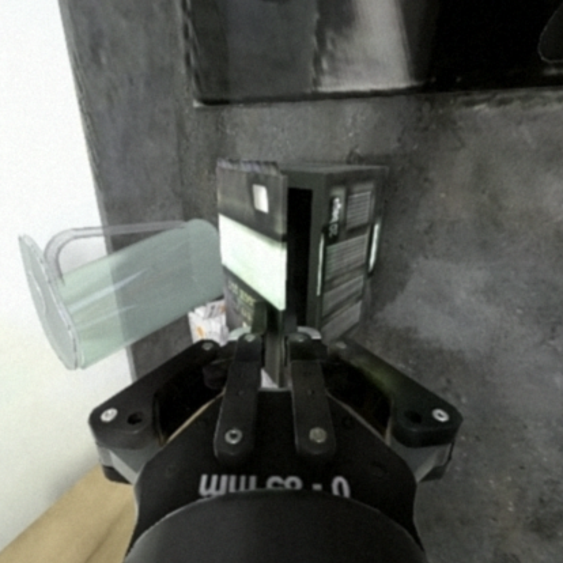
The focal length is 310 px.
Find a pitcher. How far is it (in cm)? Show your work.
Position in the image: (31, 259)
Endpoints: (19, 233), (77, 369)
Size in the image = sqrt((77 - 19)^2 + (369 - 233)^2) = 148 px
Actual size ≈ 12.9 cm
Depth = focal length * actual size / size in the image = 310 * 12.9 / 148 = 27.0 cm
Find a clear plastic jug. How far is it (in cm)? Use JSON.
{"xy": [146, 287], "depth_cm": 29.7}
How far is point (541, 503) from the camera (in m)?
0.217
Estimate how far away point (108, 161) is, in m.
0.332
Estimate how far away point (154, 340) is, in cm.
44.3
